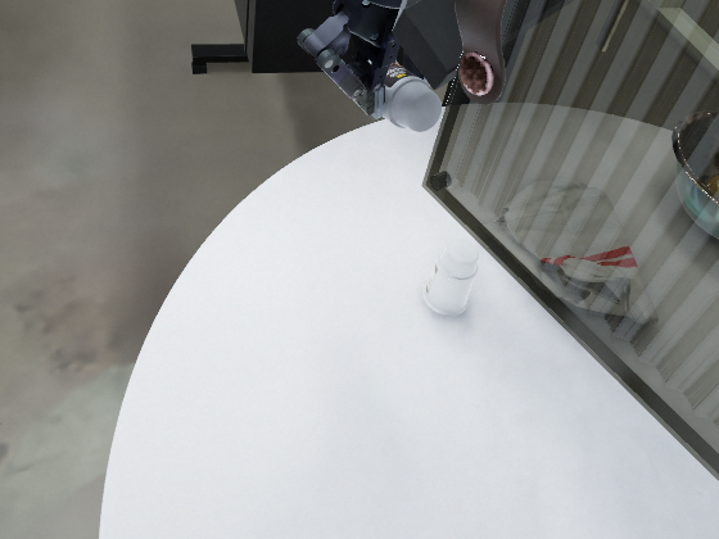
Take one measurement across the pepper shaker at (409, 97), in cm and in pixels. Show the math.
Physical span ≈ 3.7 cm
Edge pixels: (392, 122), (423, 79)
Span in pixels = √((423 - 392)² + (122 - 79)²) = 53 px
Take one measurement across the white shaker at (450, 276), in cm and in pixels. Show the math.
Physical span ≈ 3.7 cm
Edge pixels: (434, 268), (470, 286)
Span in pixels = √((470 - 434)² + (286 - 268)²) = 40 px
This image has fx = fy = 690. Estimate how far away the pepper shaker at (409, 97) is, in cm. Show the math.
Depth = focal length · physical span / span in pixels = 690 · 3.7 / 53 = 48.2 cm
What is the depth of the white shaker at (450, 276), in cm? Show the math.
Depth = focal length · physical span / span in pixels = 690 · 3.7 / 40 = 63.8 cm
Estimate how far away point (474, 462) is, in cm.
53.8
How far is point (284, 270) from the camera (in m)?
0.633
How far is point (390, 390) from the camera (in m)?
0.568
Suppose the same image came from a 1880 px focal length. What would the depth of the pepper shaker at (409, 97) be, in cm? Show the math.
Depth = focal length · physical span / span in pixels = 1880 · 3.7 / 53 = 131.2 cm
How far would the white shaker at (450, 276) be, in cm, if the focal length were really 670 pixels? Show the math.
Depth = focal length · physical span / span in pixels = 670 · 3.7 / 40 = 62.0 cm
